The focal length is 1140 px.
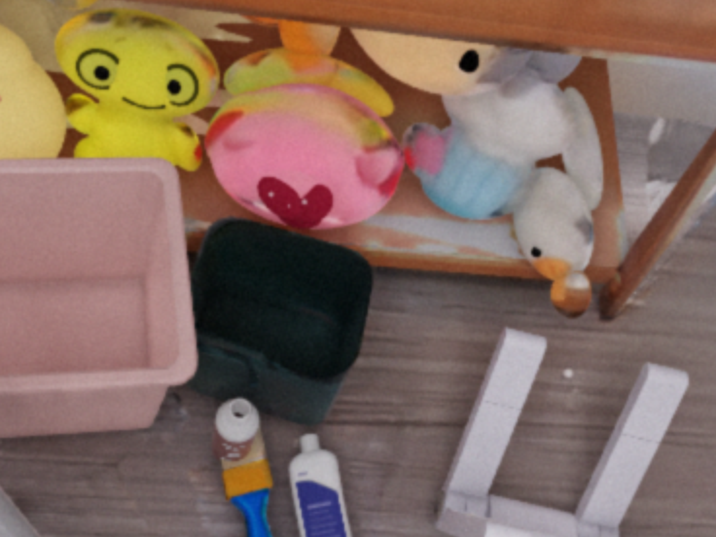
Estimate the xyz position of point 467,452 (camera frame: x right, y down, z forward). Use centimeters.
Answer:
(10.2, 17.0, 104.9)

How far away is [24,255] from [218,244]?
0.187m

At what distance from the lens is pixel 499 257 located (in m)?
1.179

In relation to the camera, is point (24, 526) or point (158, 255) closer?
point (24, 526)

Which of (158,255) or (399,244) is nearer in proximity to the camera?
(158,255)

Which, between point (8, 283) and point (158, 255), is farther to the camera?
point (8, 283)

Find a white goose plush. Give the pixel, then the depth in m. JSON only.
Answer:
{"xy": [561, 230], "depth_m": 1.136}

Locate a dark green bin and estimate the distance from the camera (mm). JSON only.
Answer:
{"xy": [257, 300], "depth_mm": 1163}

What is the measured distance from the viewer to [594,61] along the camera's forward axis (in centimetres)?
132.4

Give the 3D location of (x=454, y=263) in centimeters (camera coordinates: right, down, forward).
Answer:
(10.0, -0.5, 118.1)

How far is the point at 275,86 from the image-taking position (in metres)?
1.096

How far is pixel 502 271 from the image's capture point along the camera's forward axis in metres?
1.198

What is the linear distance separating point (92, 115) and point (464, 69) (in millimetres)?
357

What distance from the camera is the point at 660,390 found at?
1.003m

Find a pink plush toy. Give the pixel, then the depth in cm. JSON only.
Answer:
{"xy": [269, 160], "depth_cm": 106.0}

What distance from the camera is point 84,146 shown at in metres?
1.094

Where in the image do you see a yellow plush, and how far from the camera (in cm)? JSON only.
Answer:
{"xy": [131, 55], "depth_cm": 105.3}

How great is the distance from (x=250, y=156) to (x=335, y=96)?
9.9 centimetres

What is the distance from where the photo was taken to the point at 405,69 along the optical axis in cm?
109.4

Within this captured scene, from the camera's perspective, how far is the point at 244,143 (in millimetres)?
1069

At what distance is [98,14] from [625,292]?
0.598 meters
